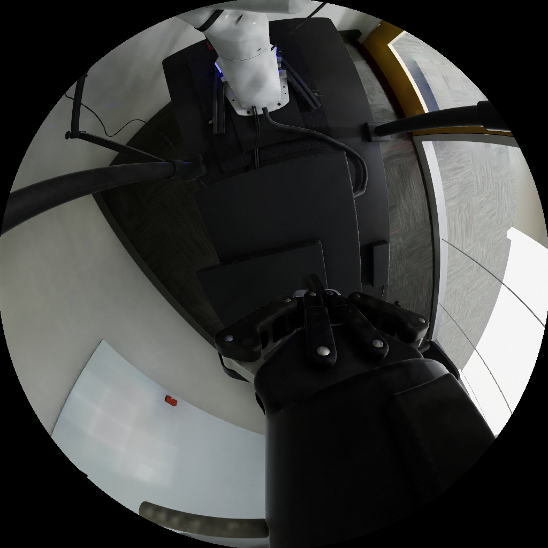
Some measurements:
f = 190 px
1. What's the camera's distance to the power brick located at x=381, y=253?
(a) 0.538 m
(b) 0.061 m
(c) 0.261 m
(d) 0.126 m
(a)
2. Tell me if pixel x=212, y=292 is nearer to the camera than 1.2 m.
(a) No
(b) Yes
(b)
